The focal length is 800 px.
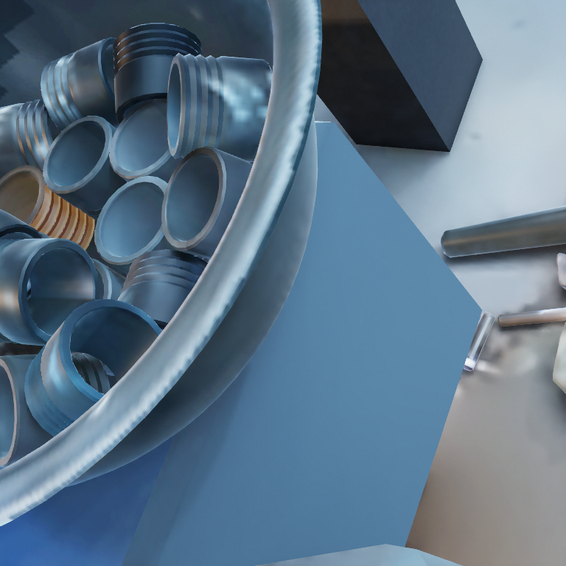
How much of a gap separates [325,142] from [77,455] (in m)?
0.138

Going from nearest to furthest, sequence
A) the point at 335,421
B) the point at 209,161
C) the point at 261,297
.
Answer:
the point at 261,297 → the point at 209,161 → the point at 335,421

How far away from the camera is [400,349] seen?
0.322 metres

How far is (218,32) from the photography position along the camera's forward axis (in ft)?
0.838

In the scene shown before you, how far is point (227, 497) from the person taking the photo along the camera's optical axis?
0.243 metres

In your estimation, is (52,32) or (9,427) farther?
(52,32)

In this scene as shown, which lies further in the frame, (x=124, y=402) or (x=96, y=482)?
(x=96, y=482)

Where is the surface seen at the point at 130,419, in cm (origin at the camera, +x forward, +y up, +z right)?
(14.9, -2.6, -2.9)

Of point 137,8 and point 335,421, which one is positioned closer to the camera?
point 137,8

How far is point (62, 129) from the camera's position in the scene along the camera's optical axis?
0.266m

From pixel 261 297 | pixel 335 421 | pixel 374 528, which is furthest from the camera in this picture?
pixel 374 528

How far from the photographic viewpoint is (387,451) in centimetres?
32.8

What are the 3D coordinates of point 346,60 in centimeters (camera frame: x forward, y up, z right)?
(89.9, 25.1, 7.2)

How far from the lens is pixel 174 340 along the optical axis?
0.152 m

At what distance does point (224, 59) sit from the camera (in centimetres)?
21.4

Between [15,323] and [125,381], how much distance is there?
60 millimetres

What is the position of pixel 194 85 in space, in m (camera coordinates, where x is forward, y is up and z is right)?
(0.206, 0.051, -0.023)

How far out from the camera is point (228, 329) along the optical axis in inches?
6.96

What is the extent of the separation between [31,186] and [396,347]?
15.1cm

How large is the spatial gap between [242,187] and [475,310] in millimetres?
208

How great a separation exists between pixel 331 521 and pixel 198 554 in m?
0.077

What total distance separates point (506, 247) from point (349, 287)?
66.4 centimetres

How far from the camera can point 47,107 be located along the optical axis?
0.261 metres
